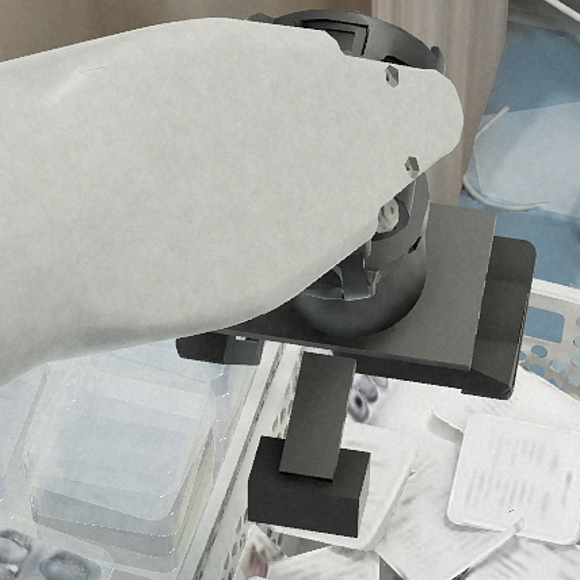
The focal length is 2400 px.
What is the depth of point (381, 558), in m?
1.18
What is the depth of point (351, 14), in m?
0.80
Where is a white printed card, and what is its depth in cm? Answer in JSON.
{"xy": [499, 457], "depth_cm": 116.8}
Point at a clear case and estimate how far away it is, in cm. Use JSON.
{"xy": [73, 431], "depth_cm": 110.0}
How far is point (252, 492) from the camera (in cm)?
89.1
